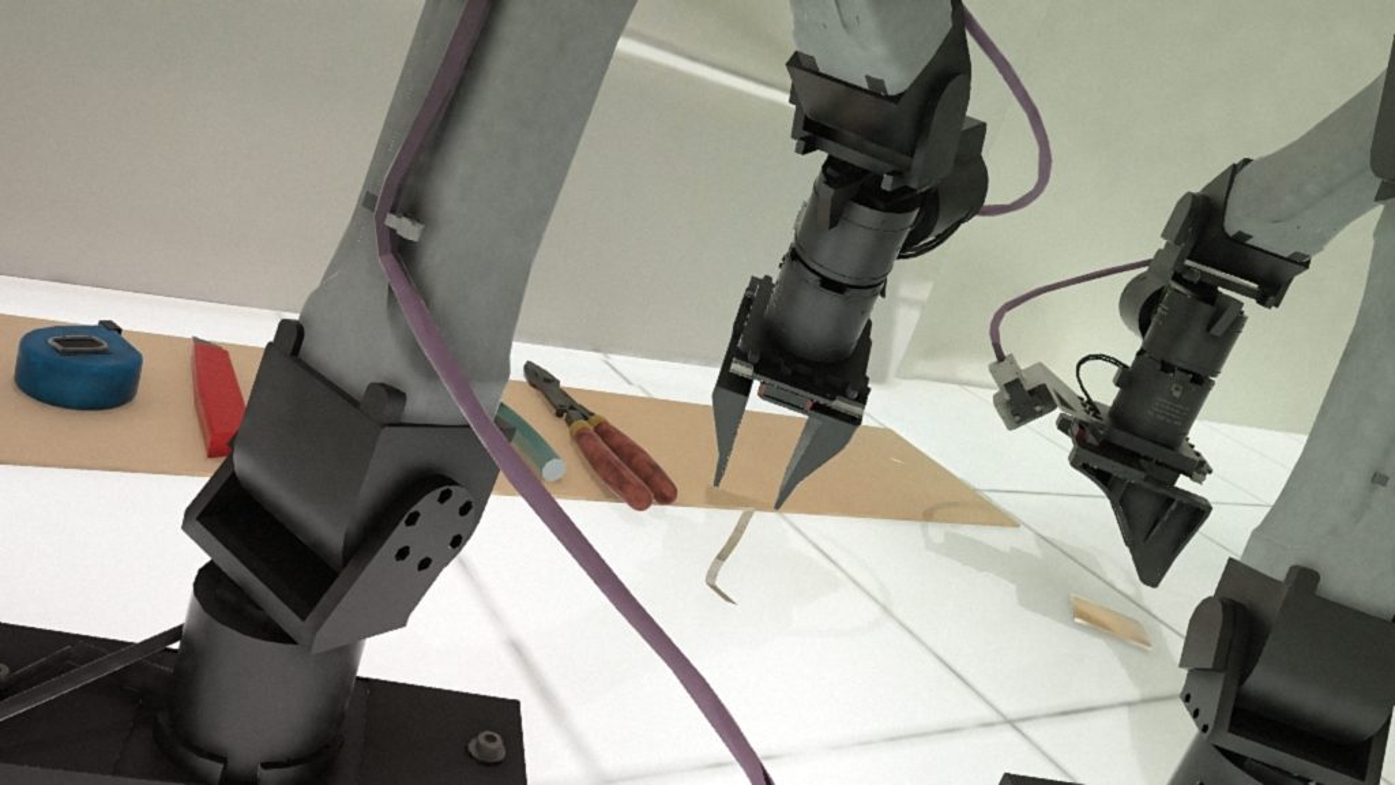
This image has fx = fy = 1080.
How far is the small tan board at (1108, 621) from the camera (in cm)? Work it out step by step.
True size ≈ 6.3 cm
Edges: (1072, 606), (1149, 638)
Apparent size = √((1149 - 1072)² + (638 - 606)²) = 83 px
Depth = focal length × true size / apparent size = 1080 × 6.3 / 83 = 82.0 cm
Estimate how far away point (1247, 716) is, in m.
0.530
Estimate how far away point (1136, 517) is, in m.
0.789
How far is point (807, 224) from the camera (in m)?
0.587
